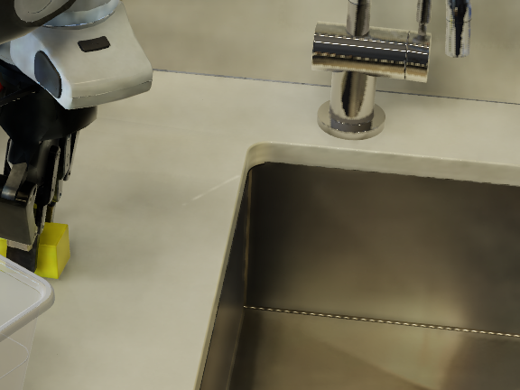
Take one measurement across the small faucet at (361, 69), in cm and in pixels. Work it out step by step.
Physical span: about 9.1 cm
Endpoints: (312, 69), (428, 69)
Apparent span = 428 - 312 = 116 px
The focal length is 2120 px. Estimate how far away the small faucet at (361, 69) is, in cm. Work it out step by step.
Depth = focal length * physical span / apparent span = 2120 * 9.1 / 116 = 166.3 cm
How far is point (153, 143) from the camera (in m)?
1.645
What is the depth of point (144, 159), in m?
1.626
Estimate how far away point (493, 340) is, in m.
1.711
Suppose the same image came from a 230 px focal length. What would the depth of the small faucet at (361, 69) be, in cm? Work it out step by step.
Depth = focal length * physical span / apparent span = 230 * 9.1 / 116 = 18.0 cm
